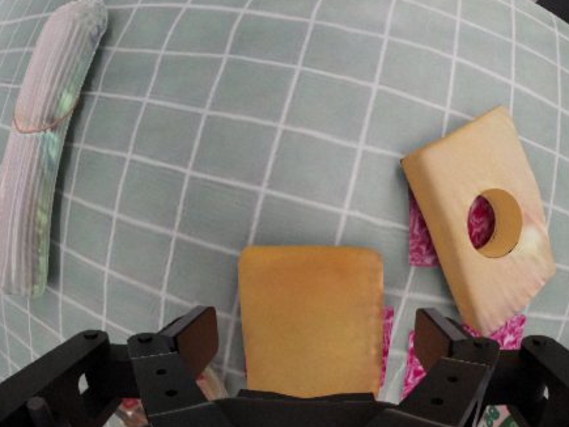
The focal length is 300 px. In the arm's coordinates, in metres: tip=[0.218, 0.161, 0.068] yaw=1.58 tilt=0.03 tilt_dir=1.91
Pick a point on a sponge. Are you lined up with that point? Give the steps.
Sponge: pixel (437, 170)
Where the gripper would land: (315, 319)
Gap right in the picture ≈ 0.058 m
Gap up in the picture ≈ 0.069 m
Picture right, in the arm's axes = (cos(yaw), sin(yaw)) = (cos(1.58), sin(1.58)) = (-0.009, 1.000)
Picture up, in the arm's axes = (-sin(yaw), cos(yaw)) = (-1.000, -0.009)
Move = gap right * picture right + gap up * picture up = 0.058 * (-0.009, 1.000) + 0.069 * (-1.000, -0.009) = (-0.070, 0.057) m
Target = tip + move = (0.218, 0.161) + (-0.070, 0.057) = (0.148, 0.218) m
Length of the move = sqrt((-0.070)^2 + 0.057^2) = 0.090 m
Lined up (within 0.02 m)? 0.090 >= 0.02, so no
